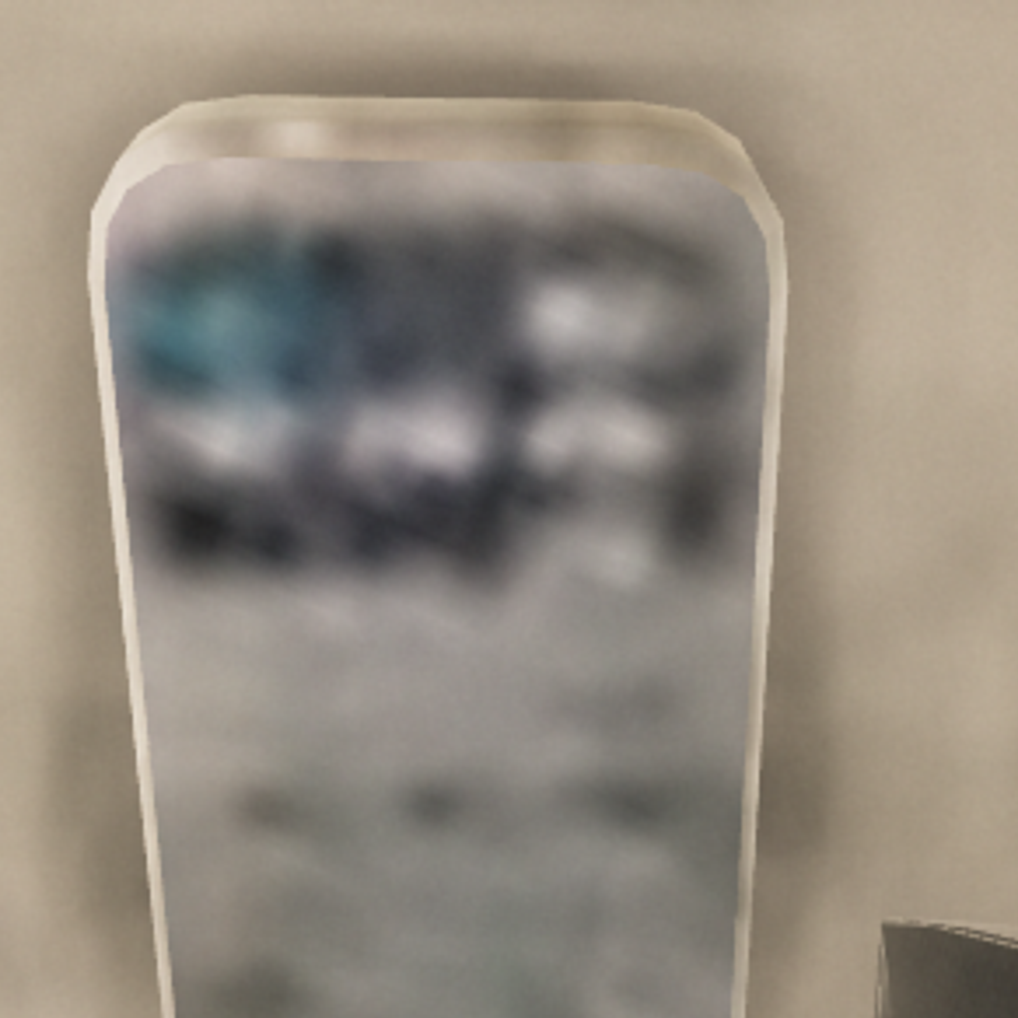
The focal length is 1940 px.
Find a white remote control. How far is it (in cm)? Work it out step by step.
Position in the image: (519, 509)
Endpoints: (133, 711), (762, 719)
Span in the image = sqrt((762 - 133)^2 + (719 - 711)^2) = 629 px
True span ≈ 4.6 cm
Depth = focal length * true span / span in the image = 1940 * 4.6 / 629 = 14.2 cm
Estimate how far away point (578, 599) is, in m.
0.139
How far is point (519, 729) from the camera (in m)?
0.144
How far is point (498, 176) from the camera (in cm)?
12.5
